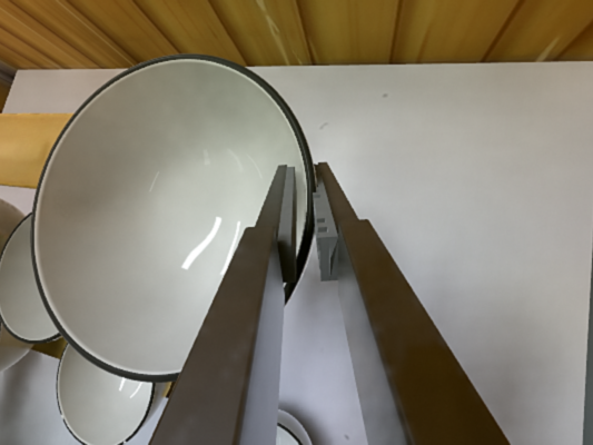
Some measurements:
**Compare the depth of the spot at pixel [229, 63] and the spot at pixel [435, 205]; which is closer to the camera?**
the spot at pixel [229, 63]

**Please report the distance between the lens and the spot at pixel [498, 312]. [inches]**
10.6 inches

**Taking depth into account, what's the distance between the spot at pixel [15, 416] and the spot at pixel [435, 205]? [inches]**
30.1 inches

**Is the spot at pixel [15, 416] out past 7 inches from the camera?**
yes

